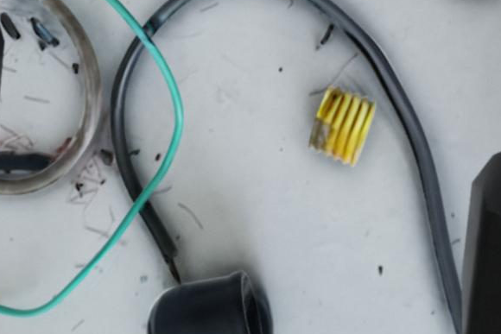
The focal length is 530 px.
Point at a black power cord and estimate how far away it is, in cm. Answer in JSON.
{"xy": [446, 266], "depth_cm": 19.8}
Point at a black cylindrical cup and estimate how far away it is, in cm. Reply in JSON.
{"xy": [227, 308], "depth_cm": 19.4}
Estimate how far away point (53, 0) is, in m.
0.23
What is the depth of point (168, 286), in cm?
23.3
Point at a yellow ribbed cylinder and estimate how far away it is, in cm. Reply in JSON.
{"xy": [344, 121], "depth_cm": 19.7}
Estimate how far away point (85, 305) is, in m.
0.24
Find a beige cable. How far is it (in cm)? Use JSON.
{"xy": [89, 116], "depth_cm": 23.2}
